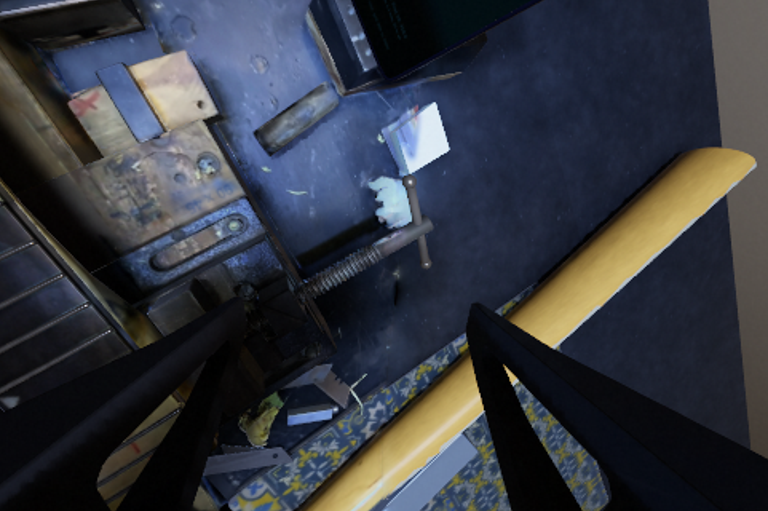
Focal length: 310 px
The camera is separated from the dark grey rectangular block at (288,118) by 0.21 m.
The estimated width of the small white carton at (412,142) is 0.05 m.
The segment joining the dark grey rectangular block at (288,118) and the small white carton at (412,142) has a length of 0.11 m.
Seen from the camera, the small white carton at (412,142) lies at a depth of 0.26 m.
